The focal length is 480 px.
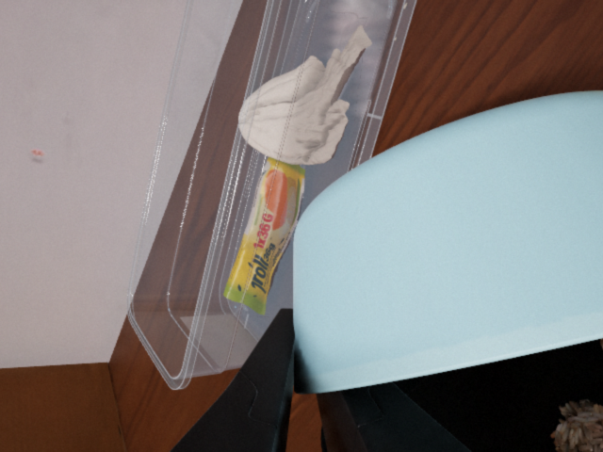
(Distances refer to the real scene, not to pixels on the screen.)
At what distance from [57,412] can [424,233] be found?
73.1 cm

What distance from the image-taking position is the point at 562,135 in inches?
3.55

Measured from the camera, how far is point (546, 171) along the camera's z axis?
8.7 cm

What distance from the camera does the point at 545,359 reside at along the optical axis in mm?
232

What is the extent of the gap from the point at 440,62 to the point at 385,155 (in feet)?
0.74

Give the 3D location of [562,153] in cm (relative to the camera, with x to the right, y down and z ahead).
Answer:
(4.7, -1.3, 8.8)

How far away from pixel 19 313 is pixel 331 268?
0.66 metres

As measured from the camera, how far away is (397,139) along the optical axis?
12.68 inches

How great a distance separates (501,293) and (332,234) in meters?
0.04

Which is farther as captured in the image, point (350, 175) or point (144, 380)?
point (144, 380)

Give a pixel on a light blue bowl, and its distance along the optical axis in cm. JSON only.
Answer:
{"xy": [452, 234], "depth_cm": 8.8}

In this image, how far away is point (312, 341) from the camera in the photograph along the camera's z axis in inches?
4.24

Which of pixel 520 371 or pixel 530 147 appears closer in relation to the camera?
pixel 530 147

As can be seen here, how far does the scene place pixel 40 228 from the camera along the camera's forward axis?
0.57m

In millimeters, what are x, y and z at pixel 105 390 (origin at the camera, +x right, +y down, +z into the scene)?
(-304, 255, 727)

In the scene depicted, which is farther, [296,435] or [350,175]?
[296,435]

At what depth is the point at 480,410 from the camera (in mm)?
255

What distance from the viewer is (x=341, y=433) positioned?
10.2cm
